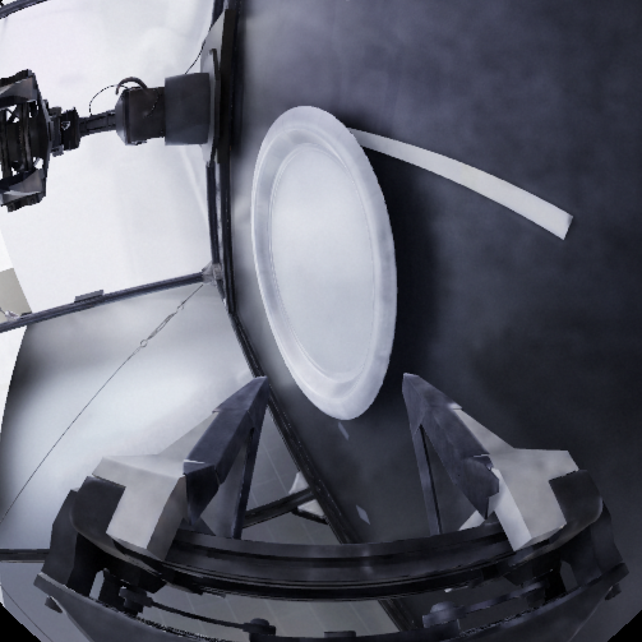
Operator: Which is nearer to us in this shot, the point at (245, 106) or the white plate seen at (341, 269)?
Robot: The white plate seen at (341, 269).
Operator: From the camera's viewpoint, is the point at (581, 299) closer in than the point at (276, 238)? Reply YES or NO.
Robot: YES.
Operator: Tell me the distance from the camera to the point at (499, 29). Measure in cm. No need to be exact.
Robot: 6 cm.
